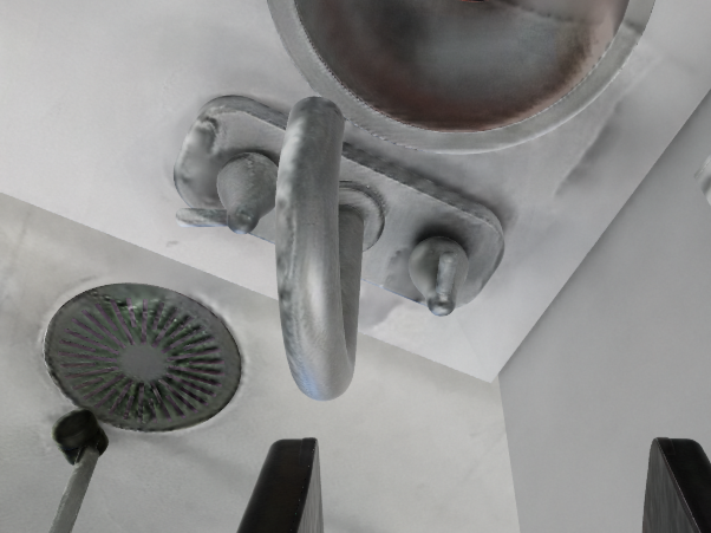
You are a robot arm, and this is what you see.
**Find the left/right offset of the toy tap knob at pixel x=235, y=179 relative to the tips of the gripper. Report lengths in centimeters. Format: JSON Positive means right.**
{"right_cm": -9.7}

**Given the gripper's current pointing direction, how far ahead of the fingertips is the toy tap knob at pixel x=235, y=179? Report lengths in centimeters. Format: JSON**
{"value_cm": 26.8}

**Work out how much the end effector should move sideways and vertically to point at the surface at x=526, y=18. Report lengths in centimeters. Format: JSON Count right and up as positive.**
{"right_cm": 3.0, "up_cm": 5.3}

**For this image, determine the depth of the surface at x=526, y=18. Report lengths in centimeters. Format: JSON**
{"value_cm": 42.8}

